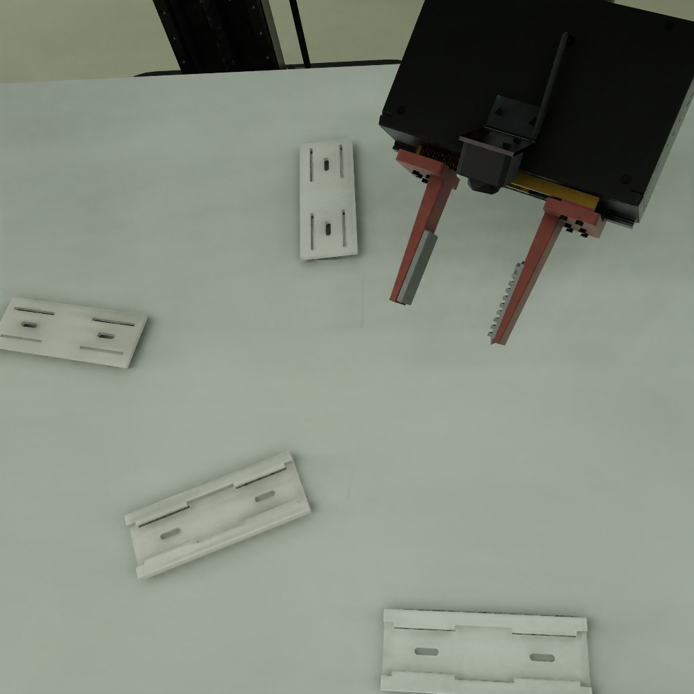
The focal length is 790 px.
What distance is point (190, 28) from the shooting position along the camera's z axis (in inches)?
42.81

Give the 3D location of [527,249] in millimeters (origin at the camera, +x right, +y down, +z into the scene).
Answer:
(124, -67, 540)

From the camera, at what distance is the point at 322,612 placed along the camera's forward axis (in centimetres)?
44.2

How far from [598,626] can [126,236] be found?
16.45 inches

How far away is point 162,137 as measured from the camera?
641mm

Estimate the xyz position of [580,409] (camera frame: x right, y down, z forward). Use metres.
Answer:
(0.142, 0.038, 0.479)

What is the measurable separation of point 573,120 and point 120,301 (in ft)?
1.110

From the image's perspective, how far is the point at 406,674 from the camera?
1.356 feet

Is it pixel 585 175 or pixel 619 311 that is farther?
pixel 619 311

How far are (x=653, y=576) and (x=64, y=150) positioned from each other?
53.9 cm

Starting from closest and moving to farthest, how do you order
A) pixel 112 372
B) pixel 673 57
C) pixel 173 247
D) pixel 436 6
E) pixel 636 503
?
pixel 673 57, pixel 436 6, pixel 636 503, pixel 112 372, pixel 173 247

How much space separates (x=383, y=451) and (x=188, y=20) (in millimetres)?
817

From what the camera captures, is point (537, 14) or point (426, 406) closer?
point (537, 14)

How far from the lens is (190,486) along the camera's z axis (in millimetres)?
490

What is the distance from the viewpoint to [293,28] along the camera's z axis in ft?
5.971

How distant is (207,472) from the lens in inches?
19.38

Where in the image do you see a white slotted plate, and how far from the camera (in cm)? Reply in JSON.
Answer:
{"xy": [230, 524], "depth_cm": 47.1}

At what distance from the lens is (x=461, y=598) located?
43.5cm
